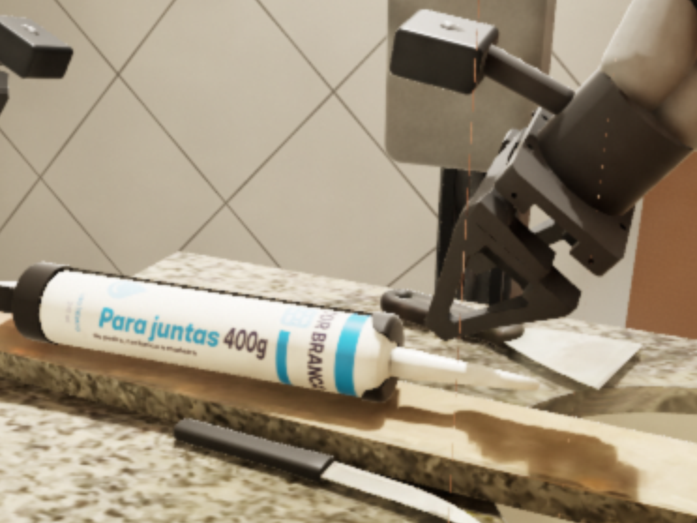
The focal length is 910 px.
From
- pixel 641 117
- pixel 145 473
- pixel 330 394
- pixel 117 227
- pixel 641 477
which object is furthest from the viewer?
pixel 117 227

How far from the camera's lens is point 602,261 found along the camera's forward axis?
40.4 centimetres

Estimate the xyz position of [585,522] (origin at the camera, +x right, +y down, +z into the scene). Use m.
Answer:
(0.120, 0.132, 0.457)

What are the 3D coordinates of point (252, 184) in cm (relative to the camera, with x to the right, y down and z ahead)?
(-22.2, -17.6, 211.7)

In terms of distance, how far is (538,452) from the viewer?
0.483 meters

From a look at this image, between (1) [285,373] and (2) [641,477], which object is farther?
(1) [285,373]

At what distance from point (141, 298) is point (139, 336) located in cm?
2.3

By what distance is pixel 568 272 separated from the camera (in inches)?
73.68

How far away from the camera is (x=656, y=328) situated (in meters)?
1.751

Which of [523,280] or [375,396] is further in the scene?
[375,396]

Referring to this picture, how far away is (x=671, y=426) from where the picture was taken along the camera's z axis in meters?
0.613

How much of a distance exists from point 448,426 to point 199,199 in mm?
1749

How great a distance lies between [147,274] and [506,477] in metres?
0.419

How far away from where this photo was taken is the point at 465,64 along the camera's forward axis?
1.366ft

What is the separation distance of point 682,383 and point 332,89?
56.99 inches

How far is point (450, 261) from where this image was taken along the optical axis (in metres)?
0.431

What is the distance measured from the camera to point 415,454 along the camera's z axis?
48.6cm
